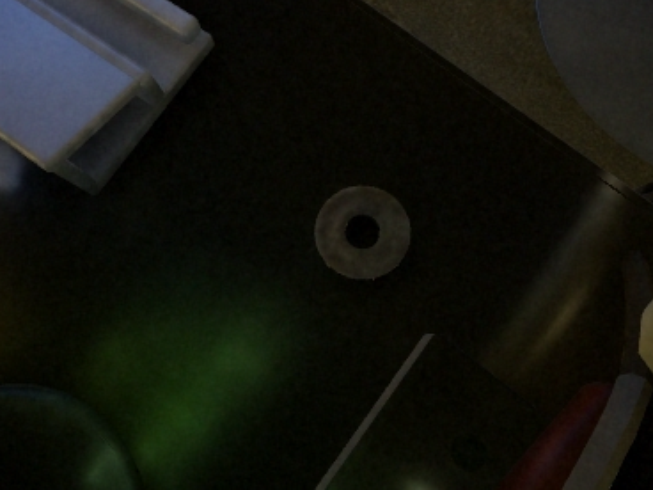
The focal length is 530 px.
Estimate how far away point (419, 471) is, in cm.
8.7
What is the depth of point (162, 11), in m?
0.110
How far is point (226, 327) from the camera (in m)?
0.106
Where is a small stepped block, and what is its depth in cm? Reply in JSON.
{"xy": [23, 82], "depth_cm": 9.8}
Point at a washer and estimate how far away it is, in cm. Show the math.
Location: (377, 197)
Endpoints: (314, 233), (409, 233)
Size in pixels = 409 − 314 = 95 px
Real size ≈ 1.9 cm
Distance = focal length × real size / size in pixels = 530 × 1.9 / 95 = 10.6 cm
